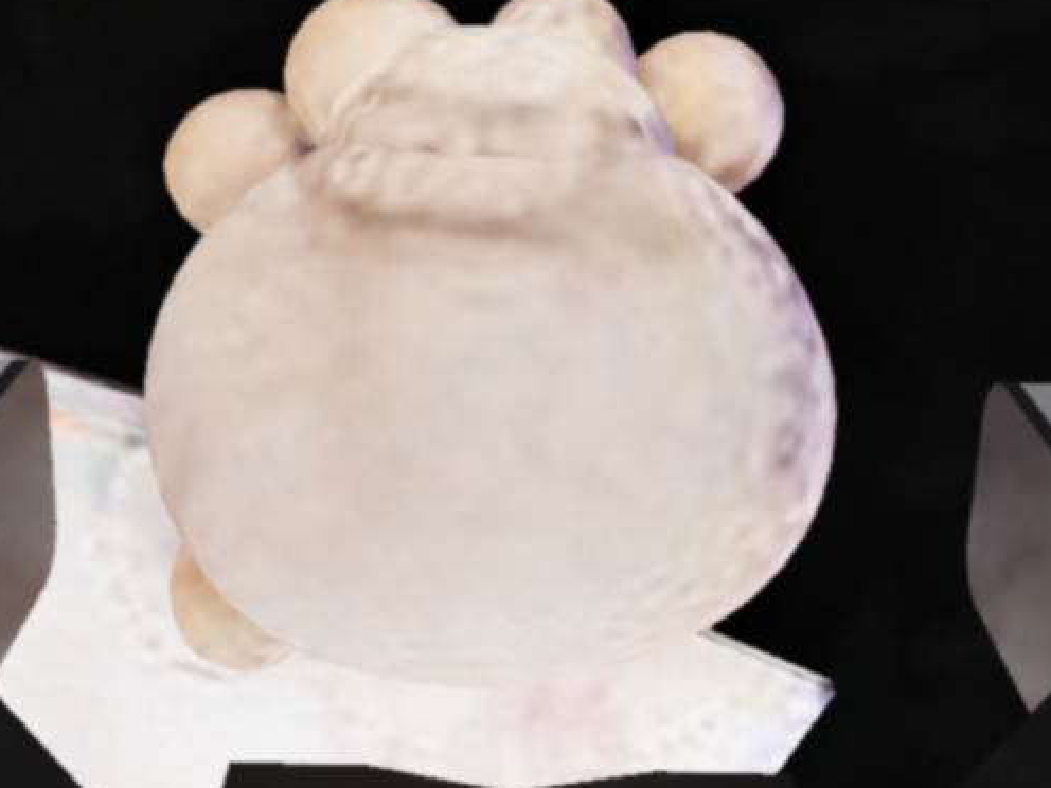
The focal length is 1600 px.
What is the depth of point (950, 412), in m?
0.196
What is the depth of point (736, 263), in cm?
15.2
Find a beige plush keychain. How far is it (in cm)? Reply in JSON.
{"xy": [410, 367], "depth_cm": 14.2}
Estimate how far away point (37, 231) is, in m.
0.188
